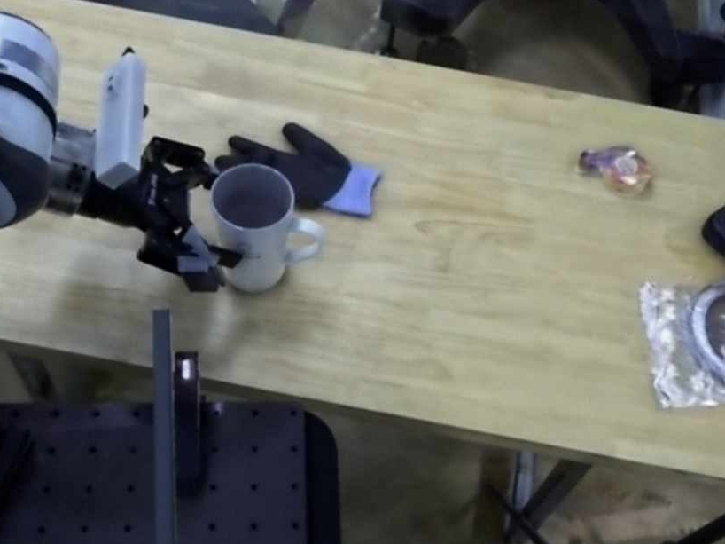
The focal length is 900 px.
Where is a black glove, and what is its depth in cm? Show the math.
Position in the image: (321, 173)
Endpoints: (235, 135), (370, 199)
Apparent size = sqrt((370 - 235)^2 + (199 - 135)^2) = 149 px
Physical size: about 18.3 cm
Distance from the camera = focal length * physical size / apparent size = 900 * 18.3 / 149 = 110.5 cm
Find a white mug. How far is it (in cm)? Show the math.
Position in the image: (263, 222)
Endpoints: (220, 174), (284, 267)
Apparent size = sqrt((284 - 220)^2 + (267 - 174)^2) = 113 px
Physical size: about 12.4 cm
Distance from the camera = focal length * physical size / apparent size = 900 * 12.4 / 113 = 98.8 cm
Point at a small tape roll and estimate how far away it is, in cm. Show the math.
Position in the image: (630, 156)
Endpoints: (589, 150), (646, 183)
Apparent size = sqrt((646 - 589)^2 + (183 - 150)^2) = 66 px
Physical size: about 8.1 cm
Distance from the camera = focal length * physical size / apparent size = 900 * 8.1 / 66 = 110.5 cm
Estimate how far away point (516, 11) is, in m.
2.268
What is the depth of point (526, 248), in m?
1.056
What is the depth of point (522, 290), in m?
1.026
